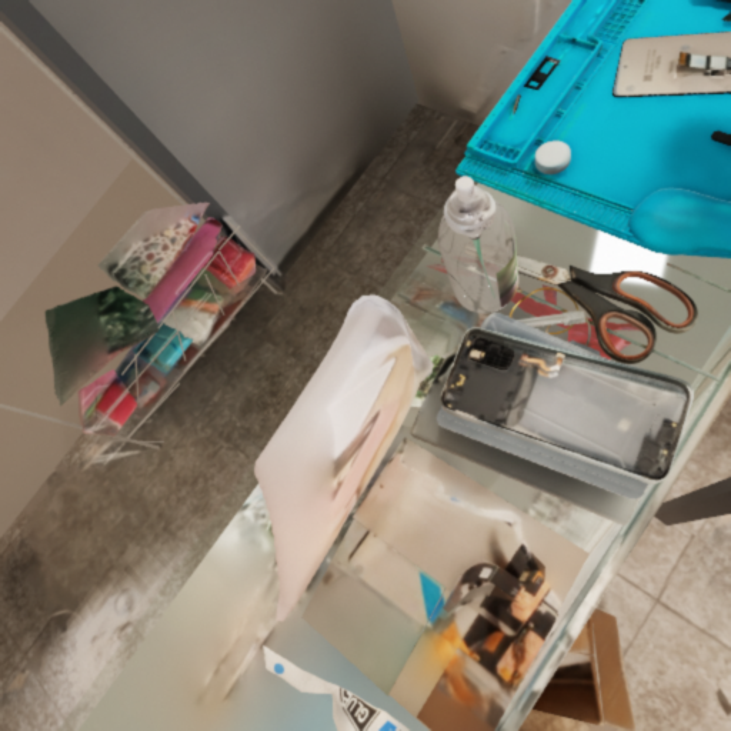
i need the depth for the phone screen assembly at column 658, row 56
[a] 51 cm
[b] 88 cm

a

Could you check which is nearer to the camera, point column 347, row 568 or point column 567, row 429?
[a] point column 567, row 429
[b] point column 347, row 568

a

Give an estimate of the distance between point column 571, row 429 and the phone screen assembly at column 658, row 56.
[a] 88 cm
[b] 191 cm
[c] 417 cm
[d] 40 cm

d

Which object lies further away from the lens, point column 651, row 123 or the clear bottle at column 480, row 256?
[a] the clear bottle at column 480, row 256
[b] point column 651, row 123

b

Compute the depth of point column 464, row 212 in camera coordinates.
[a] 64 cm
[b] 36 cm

b

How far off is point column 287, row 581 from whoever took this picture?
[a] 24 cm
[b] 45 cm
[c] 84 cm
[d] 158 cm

b

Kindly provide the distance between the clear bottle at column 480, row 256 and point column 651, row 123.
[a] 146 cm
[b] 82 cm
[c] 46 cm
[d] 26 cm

d

